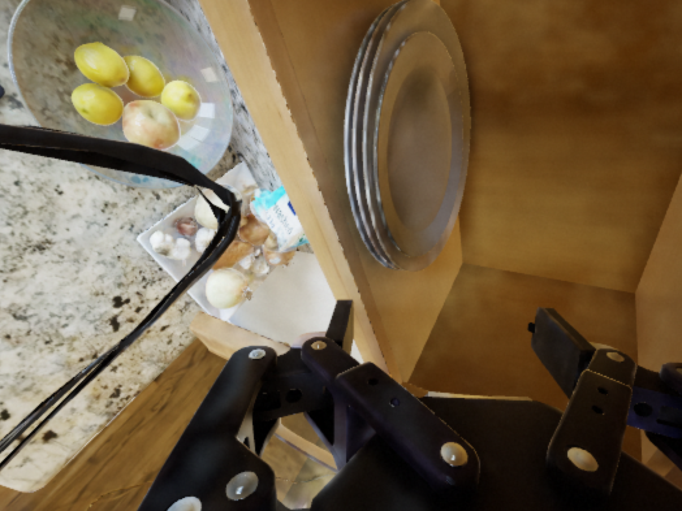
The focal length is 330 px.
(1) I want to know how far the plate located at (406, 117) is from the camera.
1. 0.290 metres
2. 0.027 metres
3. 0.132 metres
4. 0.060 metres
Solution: 1
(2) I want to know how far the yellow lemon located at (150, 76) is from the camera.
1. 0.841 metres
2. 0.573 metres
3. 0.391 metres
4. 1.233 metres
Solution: 2
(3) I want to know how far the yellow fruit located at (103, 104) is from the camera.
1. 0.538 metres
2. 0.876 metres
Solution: 1
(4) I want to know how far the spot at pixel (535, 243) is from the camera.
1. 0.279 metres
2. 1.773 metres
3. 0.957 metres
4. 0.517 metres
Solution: 4
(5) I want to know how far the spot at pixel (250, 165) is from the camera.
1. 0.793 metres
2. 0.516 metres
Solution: 1
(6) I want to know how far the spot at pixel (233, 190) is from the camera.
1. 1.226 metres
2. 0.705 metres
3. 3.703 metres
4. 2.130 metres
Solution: 2
